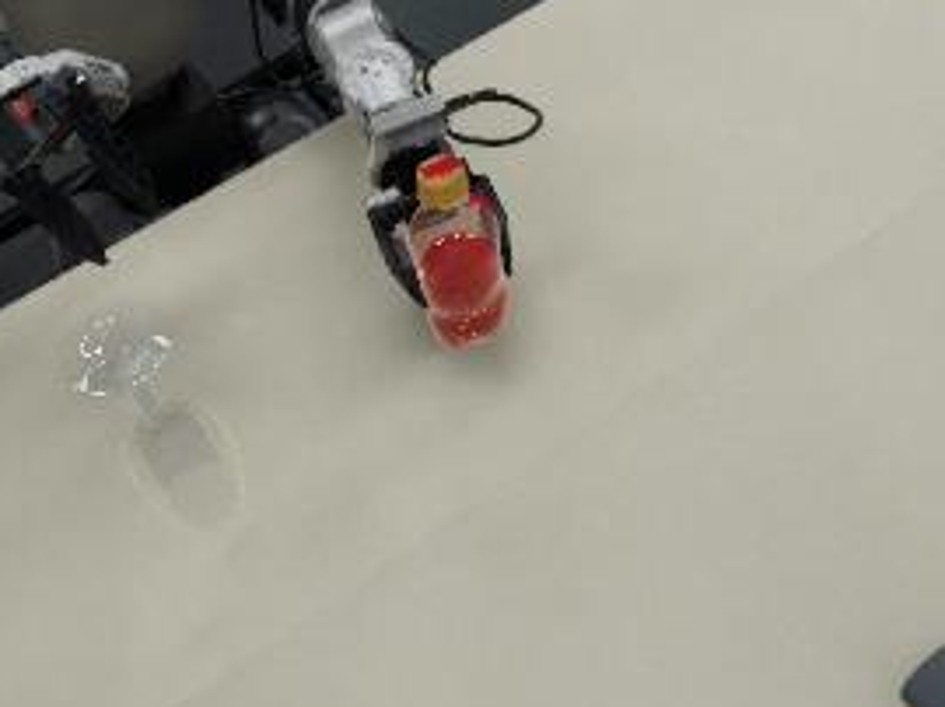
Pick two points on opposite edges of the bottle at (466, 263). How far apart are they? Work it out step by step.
Physical size: about 5.6 cm
Edges: (417, 274), (500, 256)
Apparent size = sqrt((500 - 417)^2 + (274 - 256)^2) = 85 px
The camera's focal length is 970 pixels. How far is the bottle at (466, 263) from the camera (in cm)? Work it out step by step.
Distance = focal length * physical size / apparent size = 970 * 5.6 / 85 = 63.9 cm
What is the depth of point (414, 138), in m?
0.628
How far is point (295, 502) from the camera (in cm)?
66.8
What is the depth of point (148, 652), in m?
0.622
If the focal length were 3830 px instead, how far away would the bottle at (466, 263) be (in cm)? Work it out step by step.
Distance = focal length * physical size / apparent size = 3830 * 5.6 / 85 = 252.3 cm
